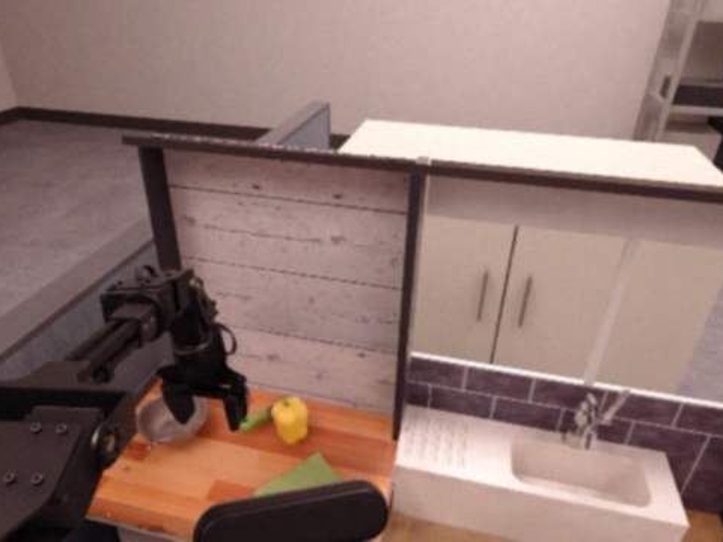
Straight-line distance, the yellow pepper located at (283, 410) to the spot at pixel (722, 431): 22.7 in.
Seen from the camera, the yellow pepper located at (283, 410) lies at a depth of 28.7 in.
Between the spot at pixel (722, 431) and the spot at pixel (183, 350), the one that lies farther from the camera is the spot at pixel (722, 431).
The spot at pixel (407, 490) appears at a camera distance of 28.2 in.
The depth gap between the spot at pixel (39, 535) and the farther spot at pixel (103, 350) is 3.8 in.
